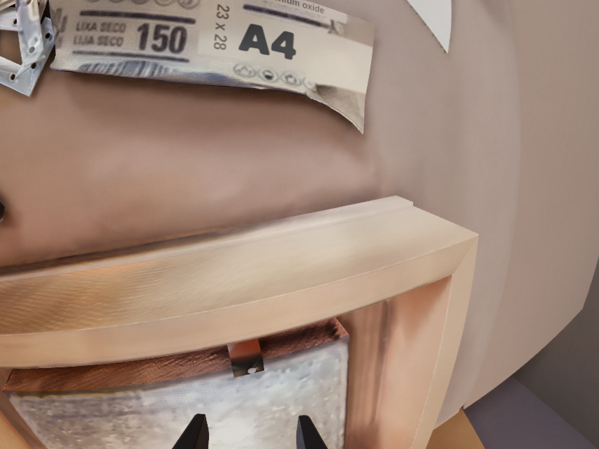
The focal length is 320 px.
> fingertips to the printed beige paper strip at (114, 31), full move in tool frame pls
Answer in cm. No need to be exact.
7 cm to the left, then 14 cm up, then 8 cm forward
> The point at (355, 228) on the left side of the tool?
No
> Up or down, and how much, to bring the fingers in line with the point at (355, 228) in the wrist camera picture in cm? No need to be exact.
4 cm up
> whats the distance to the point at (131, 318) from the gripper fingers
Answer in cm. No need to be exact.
About 6 cm
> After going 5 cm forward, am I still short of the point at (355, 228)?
Yes
